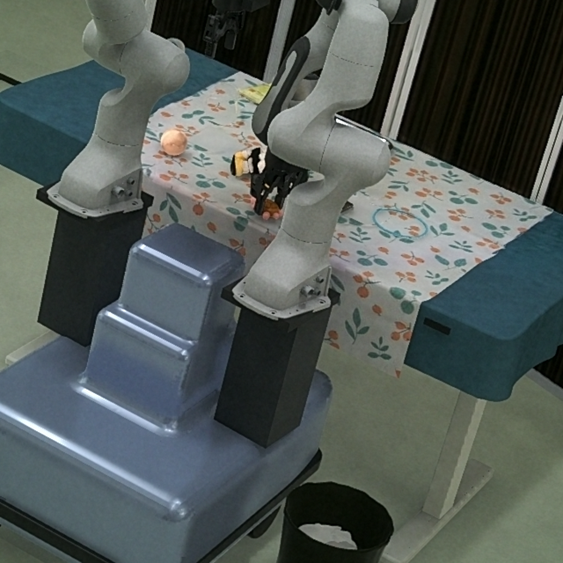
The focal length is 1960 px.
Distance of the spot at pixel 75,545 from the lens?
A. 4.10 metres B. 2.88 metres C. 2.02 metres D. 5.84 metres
A.
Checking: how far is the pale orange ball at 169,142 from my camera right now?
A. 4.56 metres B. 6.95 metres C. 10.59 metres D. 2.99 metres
A.
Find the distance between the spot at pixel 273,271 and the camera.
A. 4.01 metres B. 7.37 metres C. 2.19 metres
A.
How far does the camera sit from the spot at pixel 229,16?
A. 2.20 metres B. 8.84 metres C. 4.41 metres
C.
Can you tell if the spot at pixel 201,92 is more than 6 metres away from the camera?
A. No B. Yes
A.
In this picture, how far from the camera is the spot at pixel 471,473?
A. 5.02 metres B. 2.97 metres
A.
